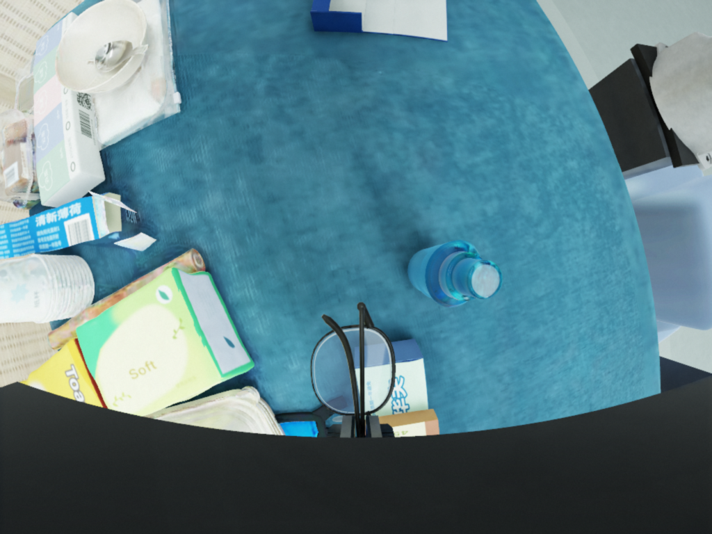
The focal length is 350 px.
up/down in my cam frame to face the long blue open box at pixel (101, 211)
Up.
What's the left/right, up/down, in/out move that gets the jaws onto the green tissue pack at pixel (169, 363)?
Left 0.150 m; up 0.013 m; forward 0.070 m.
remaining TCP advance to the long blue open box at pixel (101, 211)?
About 0.097 m.
